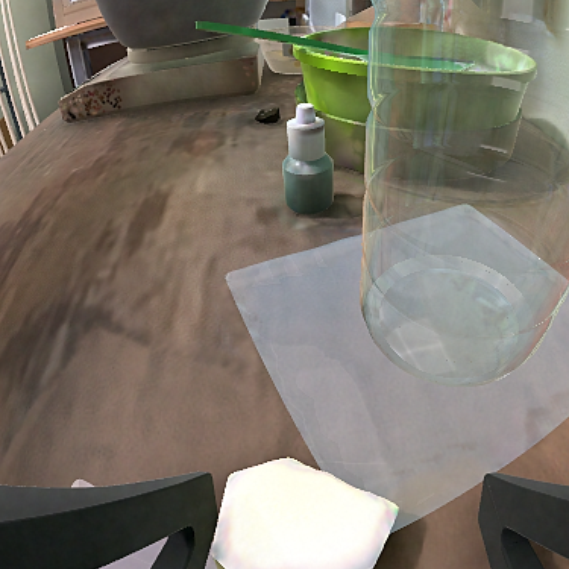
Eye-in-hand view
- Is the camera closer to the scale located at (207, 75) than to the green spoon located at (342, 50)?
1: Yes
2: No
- 2
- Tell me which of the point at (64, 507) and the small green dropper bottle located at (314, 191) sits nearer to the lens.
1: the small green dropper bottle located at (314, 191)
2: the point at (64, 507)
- 2
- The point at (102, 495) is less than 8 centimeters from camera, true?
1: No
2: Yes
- 2
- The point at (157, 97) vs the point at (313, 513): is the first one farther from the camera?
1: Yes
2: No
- 1
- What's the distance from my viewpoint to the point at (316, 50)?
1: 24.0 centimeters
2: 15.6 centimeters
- 1
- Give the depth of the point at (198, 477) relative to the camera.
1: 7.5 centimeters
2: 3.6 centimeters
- 1
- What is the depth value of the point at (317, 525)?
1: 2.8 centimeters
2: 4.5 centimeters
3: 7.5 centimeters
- 3
